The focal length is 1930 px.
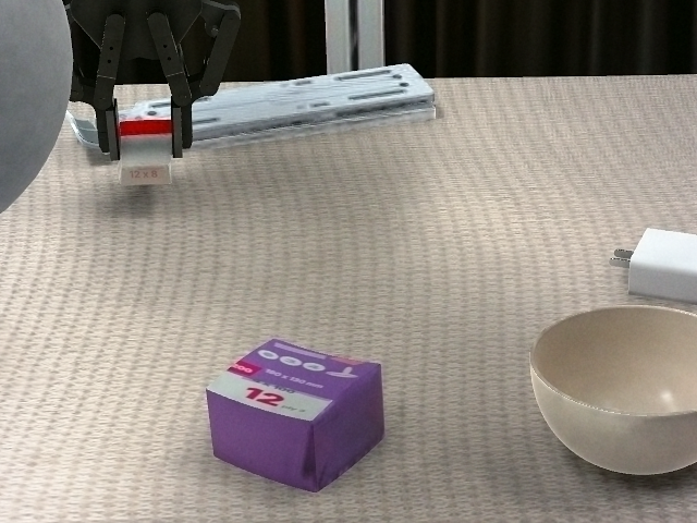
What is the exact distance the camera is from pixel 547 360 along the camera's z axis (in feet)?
3.344

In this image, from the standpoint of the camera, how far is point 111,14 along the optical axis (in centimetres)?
122.6

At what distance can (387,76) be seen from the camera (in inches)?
56.81

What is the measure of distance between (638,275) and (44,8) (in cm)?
65.3

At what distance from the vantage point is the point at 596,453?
0.965m

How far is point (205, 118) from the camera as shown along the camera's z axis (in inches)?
54.53

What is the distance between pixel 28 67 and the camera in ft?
1.815

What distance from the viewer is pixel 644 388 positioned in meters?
1.040

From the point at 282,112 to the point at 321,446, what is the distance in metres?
0.463

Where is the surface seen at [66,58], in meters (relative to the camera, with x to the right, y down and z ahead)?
(-0.084, -0.061, 0.577)

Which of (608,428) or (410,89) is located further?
(410,89)

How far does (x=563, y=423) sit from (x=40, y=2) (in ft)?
1.563

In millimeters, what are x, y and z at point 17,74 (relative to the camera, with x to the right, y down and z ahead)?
(-94, -53, 550)

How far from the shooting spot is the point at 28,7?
1.820 ft

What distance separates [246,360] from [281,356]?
0.063ft

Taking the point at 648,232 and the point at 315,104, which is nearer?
the point at 648,232

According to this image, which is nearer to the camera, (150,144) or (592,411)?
(592,411)
